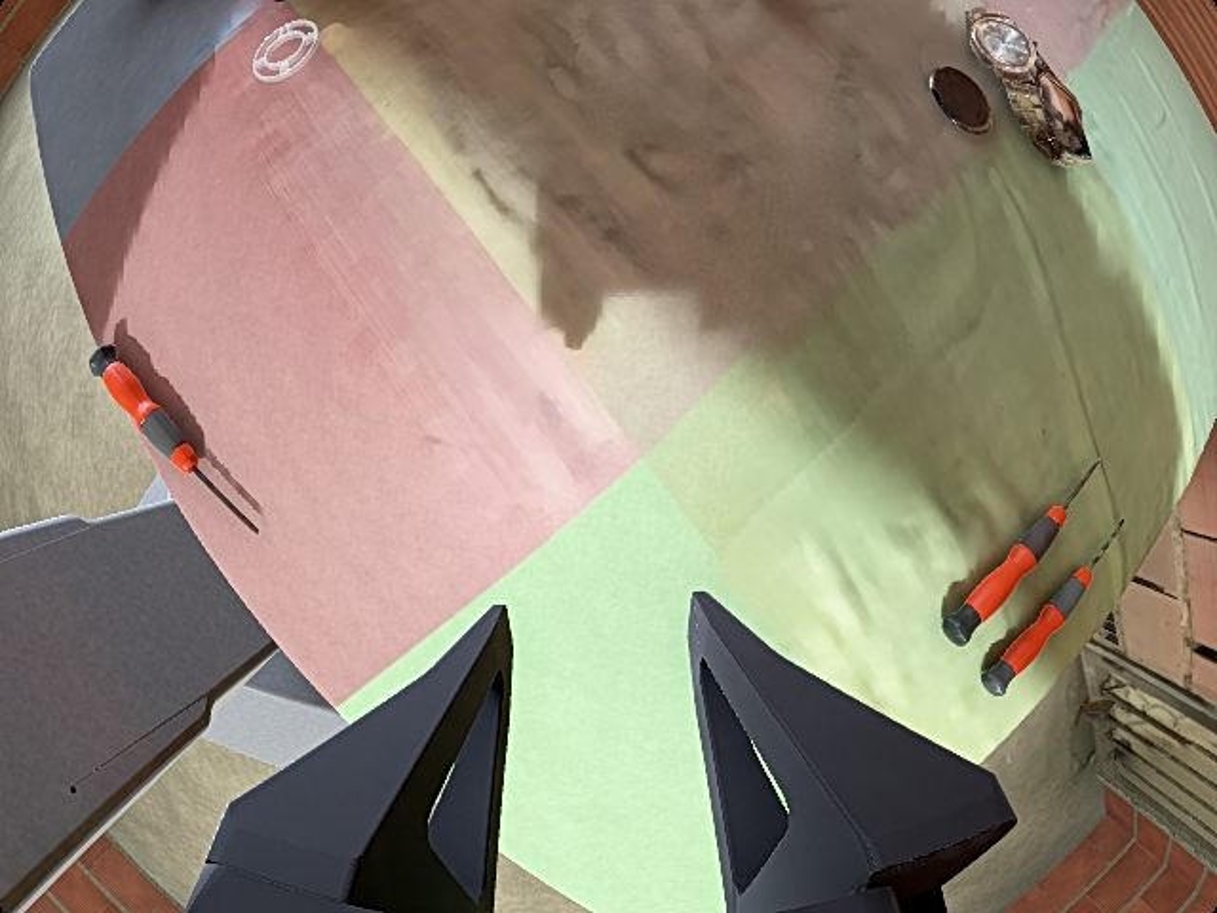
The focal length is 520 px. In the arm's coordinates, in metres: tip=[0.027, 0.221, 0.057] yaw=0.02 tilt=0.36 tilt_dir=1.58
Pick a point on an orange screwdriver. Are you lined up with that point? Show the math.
Orange screwdriver: pixel (139, 404)
Spot straight below the gripper: (596, 538)
Gap right in the picture ≈ -0.195 m
Gap up in the picture ≈ 0.057 m
Picture right, in the arm's axes = (cos(yaw), sin(yaw)) = (cos(0.02), sin(0.02)) = (1.000, 0.020)
Picture up, in the arm's axes = (-sin(yaw), cos(yaw)) = (-0.020, 1.000)
Move = gap right × picture right + gap up × picture up = -0.195 × (1.000, 0.020) + 0.057 × (-0.020, 1.000) = (-0.196, 0.053) m
New position = tip + move = (0.027, 0.221) + (-0.196, 0.053) = (-0.169, 0.274) m
Distance to move = √((-0.196)² + 0.053²) = 0.203 m
Lined up (within 0.02 m)? 0.203 ≥ 0.02, so no
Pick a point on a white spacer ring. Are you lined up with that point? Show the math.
White spacer ring: pixel (314, 35)
Spot straight below the gripper: (596, 538)
Gap right in the picture ≈ -0.124 m
Gap up in the picture ≈ 0.223 m
Picture right, in the arm's axes = (cos(yaw), sin(yaw)) = (cos(0.02), sin(0.02)) = (1.000, 0.020)
Picture up, in the arm's axes = (-sin(yaw), cos(yaw)) = (-0.020, 1.000)
Move = gap right × picture right + gap up × picture up = -0.124 × (1.000, 0.020) + 0.223 × (-0.020, 1.000) = (-0.128, 0.221) m
New position = tip + move = (0.027, 0.221) + (-0.128, 0.221) = (-0.101, 0.442) m
Distance to move = √((-0.128)² + 0.221²) = 0.255 m
Lined up (within 0.02 m)? 0.255 ≥ 0.02, so no
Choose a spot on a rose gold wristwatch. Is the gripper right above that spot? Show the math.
Rose gold wristwatch: pixel (1046, 120)
Spot straight below the gripper: (596, 538)
Gap right in the picture ≈ 0.224 m
Gap up in the picture ≈ 0.194 m
Picture right, in the arm's axes = (cos(yaw), sin(yaw)) = (cos(0.02), sin(0.02)) = (1.000, 0.020)
Picture up, in the arm's axes = (-sin(yaw), cos(yaw)) = (-0.020, 1.000)
Move = gap right × picture right + gap up × picture up = 0.224 × (1.000, 0.020) + 0.194 × (-0.020, 1.000) = (0.220, 0.198) m
New position = tip + move = (0.027, 0.221) + (0.220, 0.198) = (0.247, 0.419) m
Distance to move = √(0.220² + 0.198²) = 0.296 m
Lined up (within 0.02 m)? 0.296 ≥ 0.02, so no
